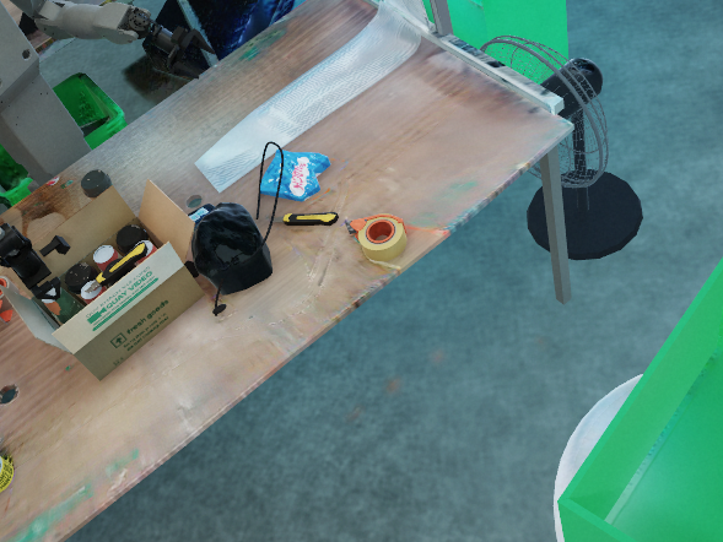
In three-dimensional space, how far apart are the spot at (71, 259) and the bubble wrap strip at (280, 125)? In centimeters, please. A rough figure will do. 72 cm
In three-dimensional space, how far apart are the tape dispenser at (392, 245) and the spot at (237, 216)? In centimeters, please. A rough figure will do. 43 cm
In three-dimensional space, how far apart are the spot at (311, 114) and the black pouch at (222, 260)? In centimeters, please. A rough figure will do. 60 cm
